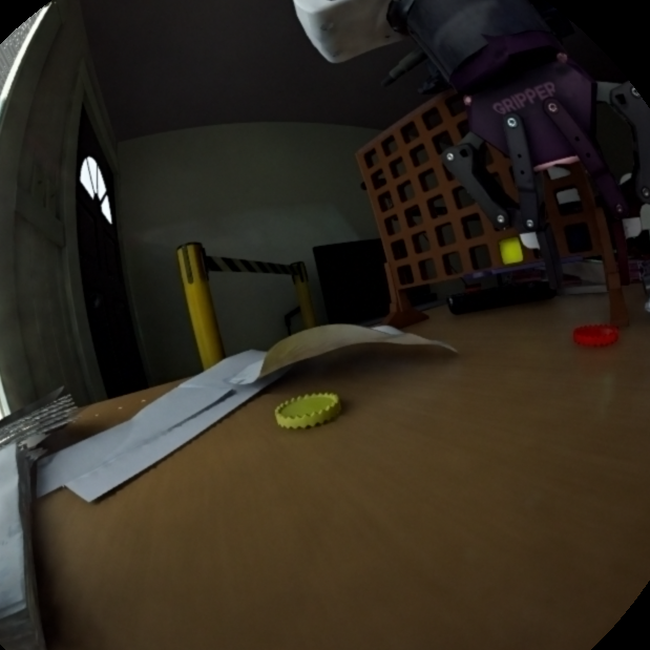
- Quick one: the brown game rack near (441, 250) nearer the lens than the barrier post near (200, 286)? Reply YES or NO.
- YES
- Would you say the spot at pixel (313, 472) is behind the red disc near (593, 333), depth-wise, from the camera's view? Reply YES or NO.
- NO
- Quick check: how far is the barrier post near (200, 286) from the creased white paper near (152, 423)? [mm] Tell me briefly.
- That's roughly 541mm.
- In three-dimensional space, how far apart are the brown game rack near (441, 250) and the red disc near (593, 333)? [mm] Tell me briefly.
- The distance is about 191mm.
